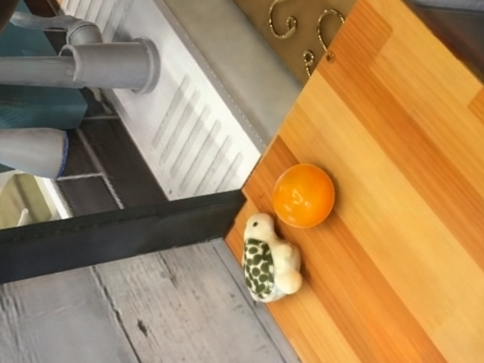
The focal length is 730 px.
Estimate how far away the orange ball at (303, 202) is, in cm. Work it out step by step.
Real size ≈ 4.2 cm
Endpoints: (303, 164), (303, 227)
Size in pixels = 227 - 164 = 63 px
Depth = focal length · real size / size in pixels = 730 · 4.2 / 63 = 48.7 cm
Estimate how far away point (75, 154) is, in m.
0.636
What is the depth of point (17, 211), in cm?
219.5
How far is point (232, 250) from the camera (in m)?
0.591
